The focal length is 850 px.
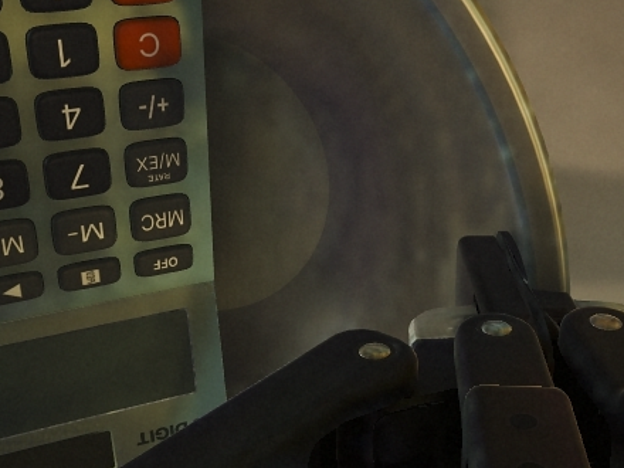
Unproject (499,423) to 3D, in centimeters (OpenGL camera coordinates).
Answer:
(2.1, -2.1, -9.5)

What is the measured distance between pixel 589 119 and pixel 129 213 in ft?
0.39

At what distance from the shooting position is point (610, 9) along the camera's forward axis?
8.17 inches

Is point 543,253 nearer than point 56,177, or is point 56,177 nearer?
point 543,253

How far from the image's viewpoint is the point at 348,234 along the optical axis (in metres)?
0.23

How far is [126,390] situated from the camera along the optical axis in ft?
0.70

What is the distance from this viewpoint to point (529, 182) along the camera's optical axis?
0.13 metres

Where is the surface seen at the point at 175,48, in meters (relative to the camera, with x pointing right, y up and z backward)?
(-0.030, 0.040, -0.184)

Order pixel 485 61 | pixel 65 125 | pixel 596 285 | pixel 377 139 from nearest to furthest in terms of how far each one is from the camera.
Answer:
pixel 485 61, pixel 65 125, pixel 377 139, pixel 596 285

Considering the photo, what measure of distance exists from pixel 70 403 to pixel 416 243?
94 millimetres

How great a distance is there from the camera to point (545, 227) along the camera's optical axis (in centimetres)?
13.5

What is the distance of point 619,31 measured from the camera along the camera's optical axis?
0.21 m

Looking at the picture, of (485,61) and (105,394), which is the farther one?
(105,394)

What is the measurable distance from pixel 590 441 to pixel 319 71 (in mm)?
117

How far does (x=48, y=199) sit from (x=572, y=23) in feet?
0.44

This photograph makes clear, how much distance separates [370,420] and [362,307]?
0.362 feet

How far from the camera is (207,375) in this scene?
0.22 metres

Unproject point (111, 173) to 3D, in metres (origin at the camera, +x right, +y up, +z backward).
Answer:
(-0.046, 0.014, -0.193)

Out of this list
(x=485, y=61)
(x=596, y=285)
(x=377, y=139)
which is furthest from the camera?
(x=596, y=285)

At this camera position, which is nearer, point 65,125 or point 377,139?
point 65,125

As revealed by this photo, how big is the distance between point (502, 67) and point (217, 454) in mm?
71

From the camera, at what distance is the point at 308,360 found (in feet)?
0.38

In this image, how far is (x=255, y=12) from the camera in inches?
8.20
